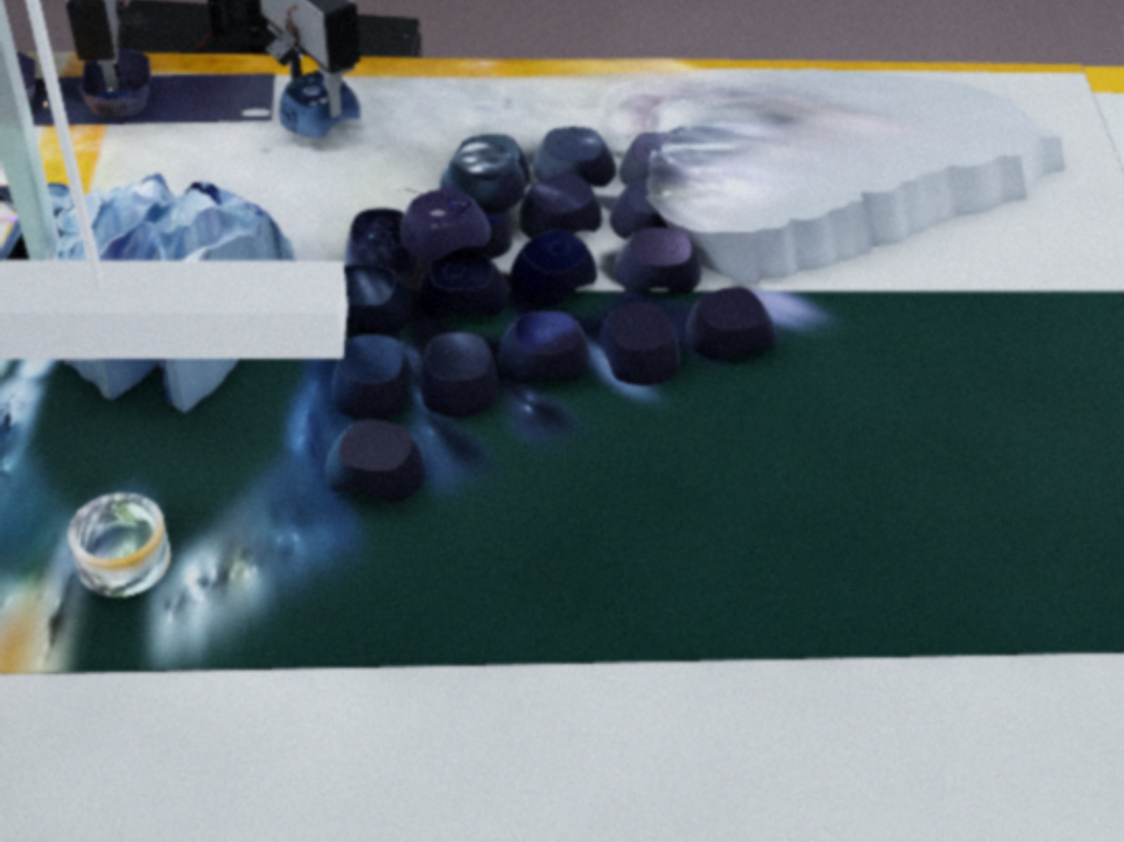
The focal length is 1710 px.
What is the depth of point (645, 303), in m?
1.95
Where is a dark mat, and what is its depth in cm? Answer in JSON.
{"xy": [171, 90], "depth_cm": 222.9}
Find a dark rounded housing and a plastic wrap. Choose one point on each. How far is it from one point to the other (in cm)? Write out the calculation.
Dark rounded housing: at (310, 94), depth: about 214.4 cm
Plastic wrap: at (946, 150), depth: about 214.0 cm
Difference in the image plane: about 79.9 cm
Depth difference = 214.4 - 214.0 = 0.4 cm
Distance = sqrt(difference in the image plane^2 + depth difference^2) = sqrt(79.9^2 + 0.4^2) = 79.9 cm
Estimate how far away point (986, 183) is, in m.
2.14
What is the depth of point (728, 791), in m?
1.57
